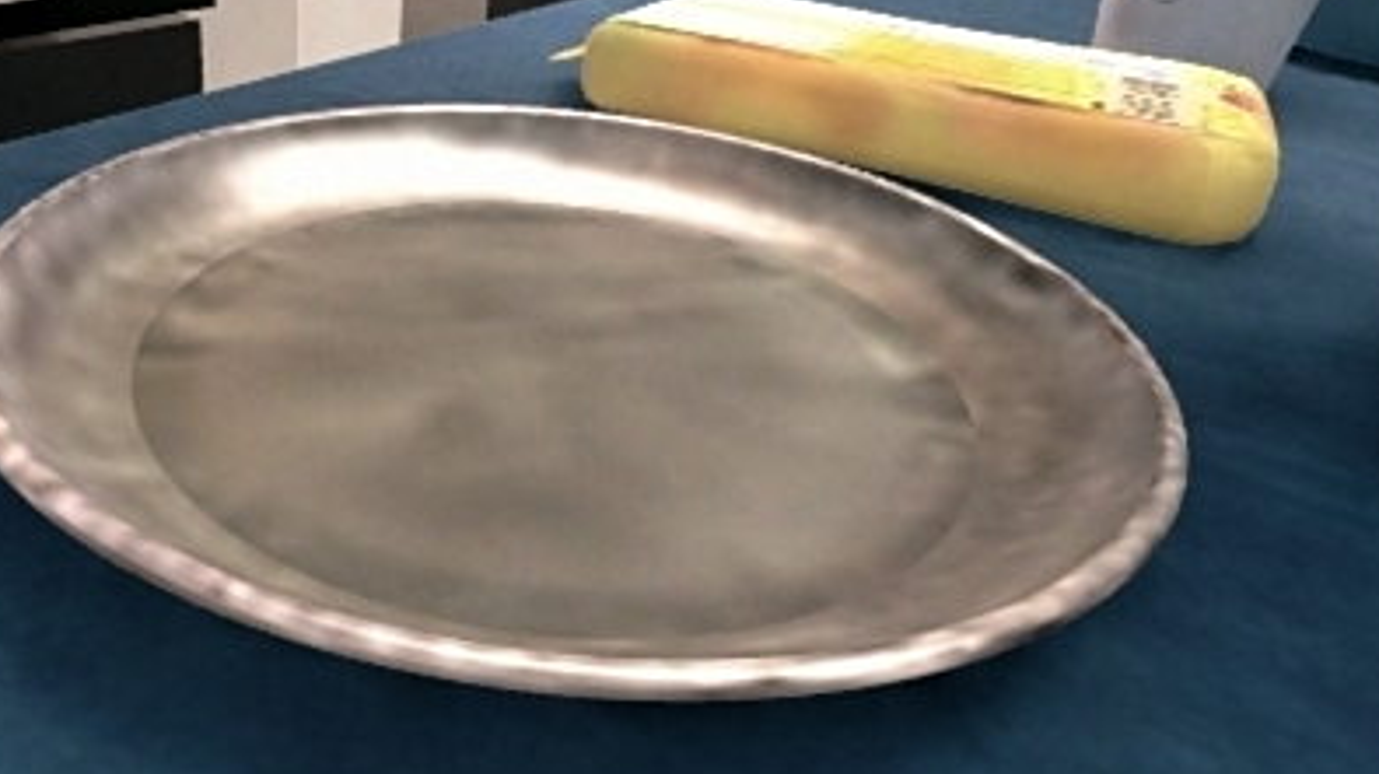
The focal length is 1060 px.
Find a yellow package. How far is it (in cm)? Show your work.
Location: (932, 92)
Edges: (602, 23), (1277, 173)
Span in the image = √((1277 − 602)² + (173 − 23)²) = 691 px
Physical span ≈ 13.5 cm
Depth = focal length × physical span / span in the image = 1060 × 13.5 / 691 = 20.7 cm
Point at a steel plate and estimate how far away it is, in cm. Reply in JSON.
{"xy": [831, 457], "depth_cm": 12.2}
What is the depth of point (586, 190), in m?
0.188
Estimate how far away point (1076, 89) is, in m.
0.218
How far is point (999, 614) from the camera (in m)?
0.080
